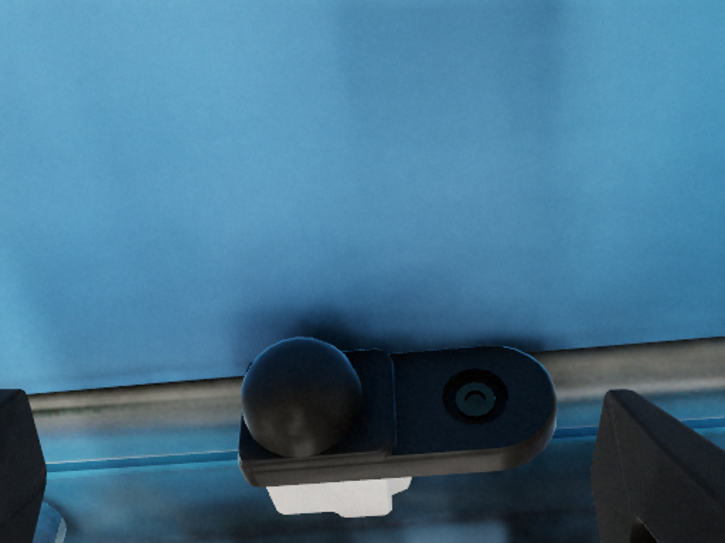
(1) In this picture, how far from the camera is point (84, 10)?
Solution: 4.2 in from the camera.
(2) How far off is point (336, 467) from whoever took this picture?
Solution: Close to 5.5 in.
(3) Tell me how far into the scene point (543, 439) sits, measured from the camera.
Solution: It's 5.5 in away.
(4) depth of point (707, 398)
Solution: 6.4 in, roughly.
(5) Compare the depth of point (324, 194) and point (4, 530); which is closer to the camera?
Solution: That's point (4, 530).
